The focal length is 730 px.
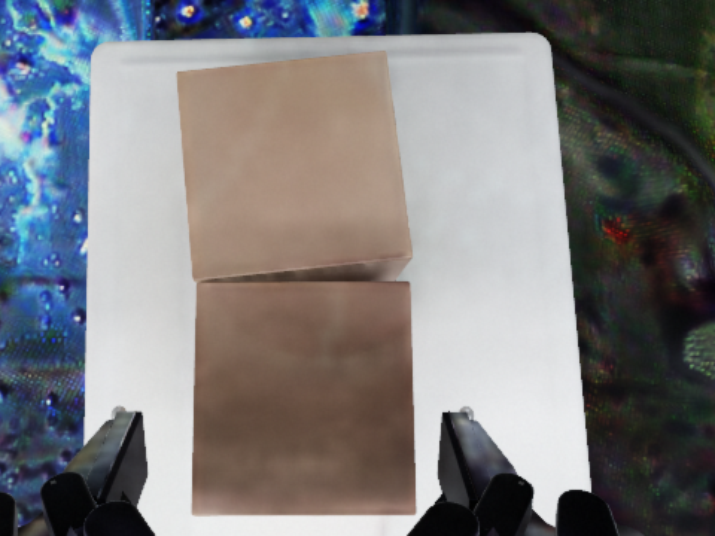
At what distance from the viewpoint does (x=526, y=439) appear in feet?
0.81

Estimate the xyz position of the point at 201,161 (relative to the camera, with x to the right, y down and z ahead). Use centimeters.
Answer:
(-4.2, -2.9, 19.4)

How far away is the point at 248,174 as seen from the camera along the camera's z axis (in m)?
0.19

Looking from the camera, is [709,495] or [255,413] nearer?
[255,413]

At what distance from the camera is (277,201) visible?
0.19 m

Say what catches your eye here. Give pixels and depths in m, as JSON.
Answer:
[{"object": "light brown block", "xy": [328, 387], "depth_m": 0.186}]

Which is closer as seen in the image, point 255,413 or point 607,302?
point 255,413

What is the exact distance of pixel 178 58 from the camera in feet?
0.85

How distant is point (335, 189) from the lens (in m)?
0.19

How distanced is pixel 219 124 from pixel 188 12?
0.32 m

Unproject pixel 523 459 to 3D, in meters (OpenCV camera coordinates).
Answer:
(0.055, 0.063, 0.245)

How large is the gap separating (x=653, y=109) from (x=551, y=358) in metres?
0.29

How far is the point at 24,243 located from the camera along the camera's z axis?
1.457 feet

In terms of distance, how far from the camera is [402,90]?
264 millimetres

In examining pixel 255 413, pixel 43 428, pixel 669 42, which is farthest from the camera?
pixel 669 42

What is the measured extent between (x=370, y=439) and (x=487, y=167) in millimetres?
118

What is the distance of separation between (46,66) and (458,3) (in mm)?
269

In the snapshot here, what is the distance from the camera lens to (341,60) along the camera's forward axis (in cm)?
20.0
